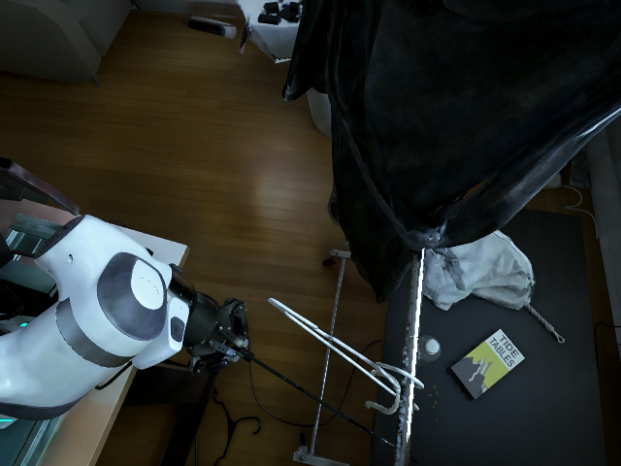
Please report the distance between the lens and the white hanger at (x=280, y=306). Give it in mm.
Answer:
around 684 millimetres
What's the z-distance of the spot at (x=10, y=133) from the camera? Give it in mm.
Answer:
around 1875 millimetres
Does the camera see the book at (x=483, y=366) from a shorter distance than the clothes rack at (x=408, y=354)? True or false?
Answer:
false
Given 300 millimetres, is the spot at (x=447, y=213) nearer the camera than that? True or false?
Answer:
false
